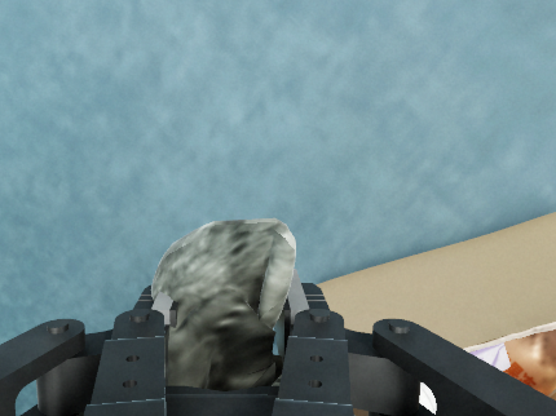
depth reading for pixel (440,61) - 15.4 in
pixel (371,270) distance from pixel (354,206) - 2.0 in
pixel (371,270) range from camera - 16.2 in
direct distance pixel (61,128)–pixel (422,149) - 10.6 in
